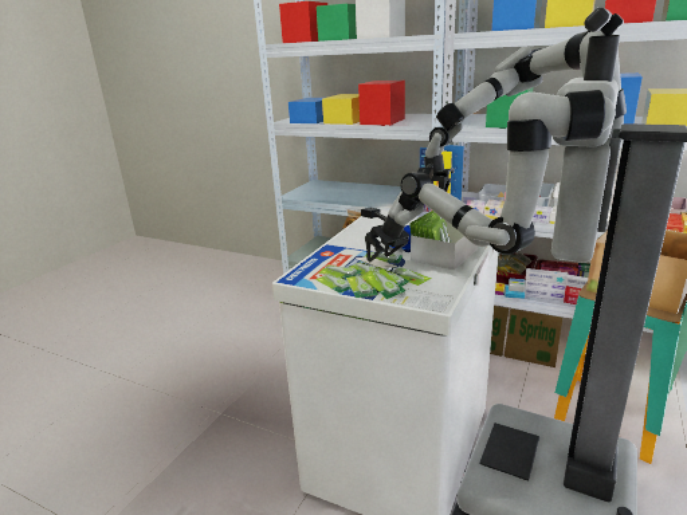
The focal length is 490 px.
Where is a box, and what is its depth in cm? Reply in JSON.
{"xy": [381, 109], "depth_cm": 230.7}
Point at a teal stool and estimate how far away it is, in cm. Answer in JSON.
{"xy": [662, 326], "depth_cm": 159.1}
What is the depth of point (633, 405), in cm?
203.5
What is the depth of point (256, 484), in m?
1.76
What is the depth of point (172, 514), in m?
1.67
